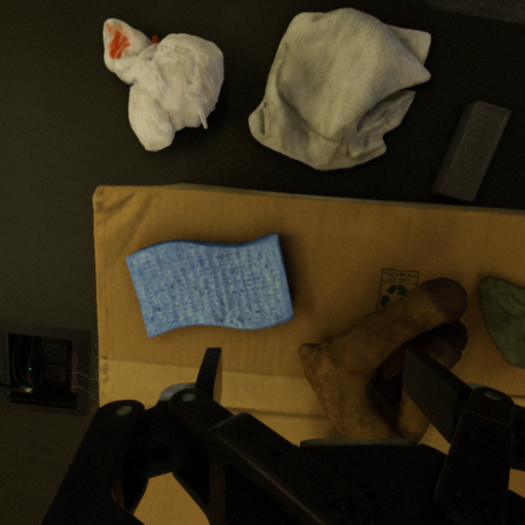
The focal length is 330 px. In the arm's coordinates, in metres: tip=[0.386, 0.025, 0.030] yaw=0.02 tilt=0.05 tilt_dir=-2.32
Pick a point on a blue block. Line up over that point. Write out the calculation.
Blue block: pixel (219, 292)
Going straight down, the gripper lands at: (291, 293)
Offset right in the image ≈ -0.054 m
Offset up in the image ≈ 0.006 m
Image right, in the arm's axes = (cos(yaw), sin(yaw)) = (cos(0.02), sin(0.02)) = (1.000, 0.020)
Image up, in the arm's axes = (-sin(yaw), cos(yaw)) = (-0.020, 1.000)
Move = offset right × image right + offset up × image up = -0.054 × (1.000, 0.020) + 0.006 × (-0.020, 1.000) = (-0.054, 0.005) m
Goal = tip + move = (0.386, 0.025) + (-0.054, 0.005) = (0.332, 0.030) m
Length of the move = √((-0.054)² + 0.005²) = 0.054 m
Lined up already (within 0.02 m)? 0.054 ≥ 0.02, so no
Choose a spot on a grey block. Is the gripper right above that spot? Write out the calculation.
Grey block: pixel (478, 147)
Going straight down, the gripper lands at: (291, 293)
Offset right in the image ≈ 0.269 m
Offset up in the image ≈ 0.141 m
Image right, in the arm's axes = (cos(yaw), sin(yaw)) = (cos(0.02), sin(0.02)) = (1.000, 0.020)
Image up, in the arm's axes = (-sin(yaw), cos(yaw)) = (-0.020, 1.000)
Move = offset right × image right + offset up × image up = 0.269 × (1.000, 0.020) + 0.141 × (-0.020, 1.000) = (0.266, 0.146) m
Goal = tip + move = (0.386, 0.025) + (0.266, 0.146) = (0.652, 0.171) m
Length of the move = √(0.266² + 0.146²) = 0.303 m
Lined up (within 0.02 m)? 0.303 ≥ 0.02, so no
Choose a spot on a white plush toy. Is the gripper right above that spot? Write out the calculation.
White plush toy: pixel (183, 71)
Going straight down, the gripper lands at: (291, 293)
Offset right in the image ≈ -0.122 m
Offset up in the image ≈ 0.209 m
Image right, in the arm's axes = (cos(yaw), sin(yaw)) = (cos(0.02), sin(0.02)) = (1.000, 0.020)
Image up, in the arm's axes = (-sin(yaw), cos(yaw)) = (-0.020, 1.000)
Move = offset right × image right + offset up × image up = -0.122 × (1.000, 0.020) + 0.209 × (-0.020, 1.000) = (-0.126, 0.207) m
Goal = tip + move = (0.386, 0.025) + (-0.126, 0.207) = (0.260, 0.232) m
Length of the move = √((-0.126)² + 0.207²) = 0.242 m
Lined up (within 0.02 m)? 0.242 ≥ 0.02, so no
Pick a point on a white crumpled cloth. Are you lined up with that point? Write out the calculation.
White crumpled cloth: pixel (343, 127)
Going straight down, the gripper lands at: (291, 293)
Offset right in the image ≈ 0.079 m
Offset up in the image ≈ 0.157 m
Image right, in the arm's axes = (cos(yaw), sin(yaw)) = (cos(0.02), sin(0.02)) = (1.000, 0.020)
Image up, in the arm's axes = (-sin(yaw), cos(yaw)) = (-0.020, 1.000)
Move = offset right × image right + offset up × image up = 0.079 × (1.000, 0.020) + 0.157 × (-0.020, 1.000) = (0.076, 0.159) m
Goal = tip + move = (0.386, 0.025) + (0.076, 0.159) = (0.462, 0.184) m
Length of the move = √(0.076² + 0.159²) = 0.176 m
Lined up (within 0.02 m)? 0.176 ≥ 0.02, so no
